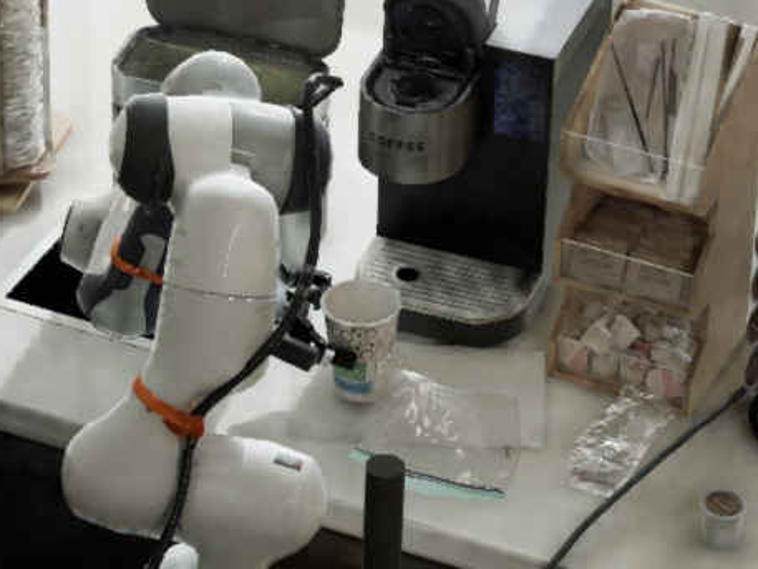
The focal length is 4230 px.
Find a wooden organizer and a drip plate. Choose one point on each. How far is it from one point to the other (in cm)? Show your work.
Wooden organizer: at (728, 272), depth ≈ 463.1 cm
Drip plate: at (461, 299), depth ≈ 473.5 cm
Gap across the image ≈ 29.3 cm
Depth gap = 473.5 − 463.1 = 10.4 cm
Distance = √(gap across the image² + depth gap²) = √(29.3² + 10.4²) = 31.1 cm
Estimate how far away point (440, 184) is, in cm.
476.2
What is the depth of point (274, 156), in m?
4.080
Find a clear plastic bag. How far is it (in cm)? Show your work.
Pixel: (480, 433)
Edge pixels: (380, 412), (517, 463)
Span in pixels = √((517 − 380)² + (463 − 412)²) = 146 px
Real span ≈ 15.6 cm
Distance from the camera = focal length × real span / span in pixels = 4230 × 15.6 / 146 = 452.0 cm
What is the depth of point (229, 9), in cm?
481.8
